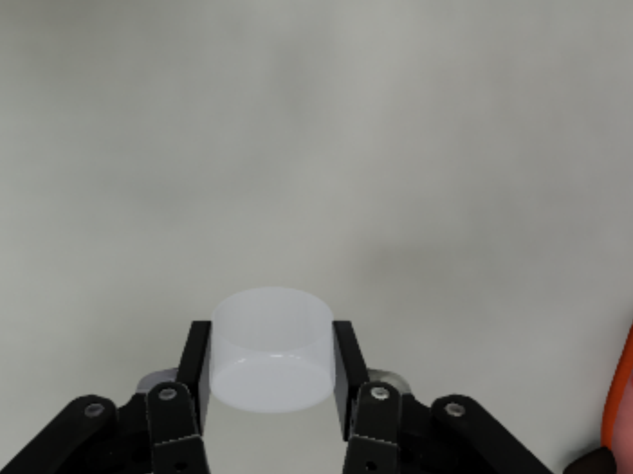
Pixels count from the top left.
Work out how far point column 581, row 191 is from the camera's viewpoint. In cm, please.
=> approx. 24.3 cm
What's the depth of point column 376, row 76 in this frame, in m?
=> approx. 0.199 m
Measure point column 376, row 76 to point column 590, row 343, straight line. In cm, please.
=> approx. 21.6 cm
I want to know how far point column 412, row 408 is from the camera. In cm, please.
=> approx. 13.9 cm
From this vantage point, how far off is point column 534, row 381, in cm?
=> approx. 32.6 cm
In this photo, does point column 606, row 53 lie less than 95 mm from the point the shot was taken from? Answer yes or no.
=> no
